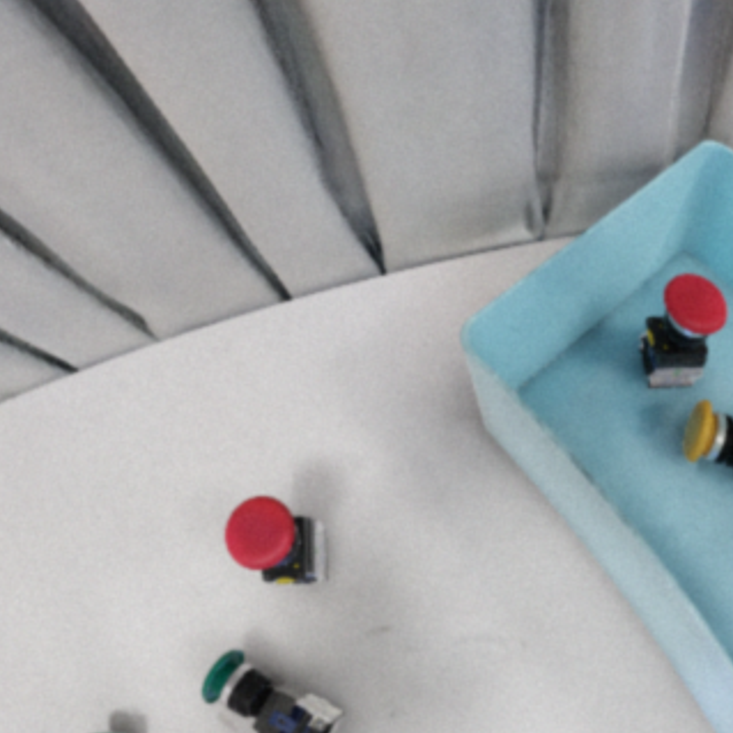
In this photo, of the surface at 646,361 and the surface at 612,511, the more distant one is the surface at 646,361.
The extra depth of the surface at 688,260 over the red button at pixel 263,525 is 4 inches.
The camera sees the green button at pixel 315,724 at a depth of 9 inches.
Between the surface at 637,396 and the surface at 508,313, the lens is nearest to the surface at 508,313.
The surface at 676,474 appears at a camera distance of 11 inches.
